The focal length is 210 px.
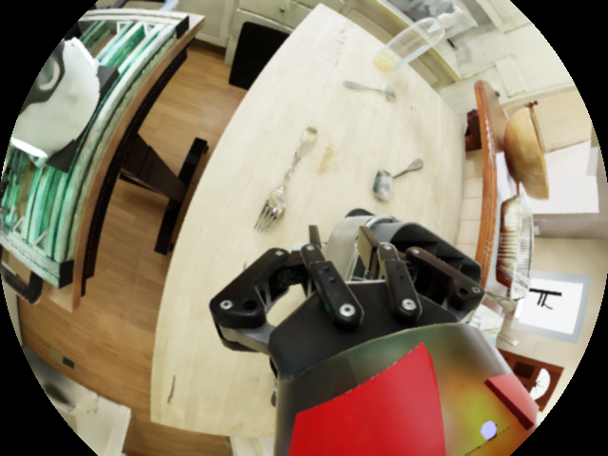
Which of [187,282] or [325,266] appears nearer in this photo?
[325,266]

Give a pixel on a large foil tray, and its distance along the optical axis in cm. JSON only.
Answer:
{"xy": [513, 254], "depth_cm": 28.8}

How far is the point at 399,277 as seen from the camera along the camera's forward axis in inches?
3.54

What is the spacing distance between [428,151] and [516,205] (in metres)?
0.265

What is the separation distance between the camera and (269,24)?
706 mm

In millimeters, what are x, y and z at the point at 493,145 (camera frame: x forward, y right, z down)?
(362, 491, -213)

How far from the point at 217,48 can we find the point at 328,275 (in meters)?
1.675

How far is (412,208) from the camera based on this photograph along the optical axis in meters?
0.429

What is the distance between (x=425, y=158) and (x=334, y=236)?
0.372 meters

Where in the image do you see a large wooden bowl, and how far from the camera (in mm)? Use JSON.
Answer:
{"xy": [527, 161], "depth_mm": 293}

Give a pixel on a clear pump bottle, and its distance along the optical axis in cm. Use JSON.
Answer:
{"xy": [421, 41], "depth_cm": 26.9}

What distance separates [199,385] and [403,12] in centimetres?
139.5

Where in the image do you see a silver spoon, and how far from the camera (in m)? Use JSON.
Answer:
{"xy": [386, 190], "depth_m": 0.368}

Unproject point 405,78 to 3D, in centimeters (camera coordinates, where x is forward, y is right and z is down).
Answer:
(44.2, 28.4, -41.9)

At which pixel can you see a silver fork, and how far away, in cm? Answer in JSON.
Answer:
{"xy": [275, 199], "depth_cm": 29.3}

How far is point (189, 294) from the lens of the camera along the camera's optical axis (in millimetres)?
262

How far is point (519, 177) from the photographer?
0.345 m

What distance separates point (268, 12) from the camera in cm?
63.6

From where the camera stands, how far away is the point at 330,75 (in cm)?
34.7

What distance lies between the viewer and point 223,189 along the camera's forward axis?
28.1cm

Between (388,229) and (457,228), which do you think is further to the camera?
(457,228)

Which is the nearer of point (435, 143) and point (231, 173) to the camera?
point (231, 173)
